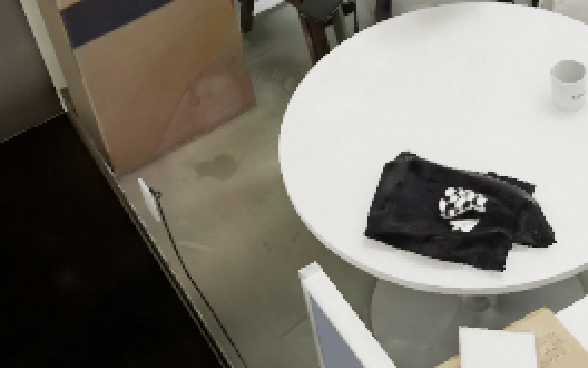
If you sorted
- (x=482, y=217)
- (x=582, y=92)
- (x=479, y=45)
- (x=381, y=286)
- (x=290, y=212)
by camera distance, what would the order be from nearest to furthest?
1. (x=482, y=217)
2. (x=582, y=92)
3. (x=479, y=45)
4. (x=381, y=286)
5. (x=290, y=212)

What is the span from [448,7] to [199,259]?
1108 millimetres

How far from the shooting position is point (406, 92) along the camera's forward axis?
2796 mm

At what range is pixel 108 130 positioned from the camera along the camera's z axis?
3605 mm

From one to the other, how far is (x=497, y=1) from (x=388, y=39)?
0.323 m

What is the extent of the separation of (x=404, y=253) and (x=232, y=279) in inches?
41.32

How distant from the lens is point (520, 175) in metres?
2.576

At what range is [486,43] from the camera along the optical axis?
113.05 inches

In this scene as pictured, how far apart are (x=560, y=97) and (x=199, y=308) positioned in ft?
4.217

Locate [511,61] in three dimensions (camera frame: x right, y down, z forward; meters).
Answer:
(0.536, -0.303, 2.818)

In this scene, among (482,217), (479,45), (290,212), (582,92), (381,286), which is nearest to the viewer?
(482,217)

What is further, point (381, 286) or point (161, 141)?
point (161, 141)

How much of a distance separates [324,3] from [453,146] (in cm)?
77.1

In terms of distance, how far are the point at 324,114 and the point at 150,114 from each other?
103.2 centimetres

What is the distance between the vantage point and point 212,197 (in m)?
3.655

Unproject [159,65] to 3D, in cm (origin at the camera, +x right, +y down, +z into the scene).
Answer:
(-42.1, -36.9, 355.3)

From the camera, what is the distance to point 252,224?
3.559 metres

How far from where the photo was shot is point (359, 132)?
2729 millimetres

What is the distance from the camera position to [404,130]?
2.714 m

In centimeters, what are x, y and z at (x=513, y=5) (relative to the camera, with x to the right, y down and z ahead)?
(56.8, -46.2, 295.1)

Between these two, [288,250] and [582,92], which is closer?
[582,92]

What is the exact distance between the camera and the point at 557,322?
222.0 centimetres
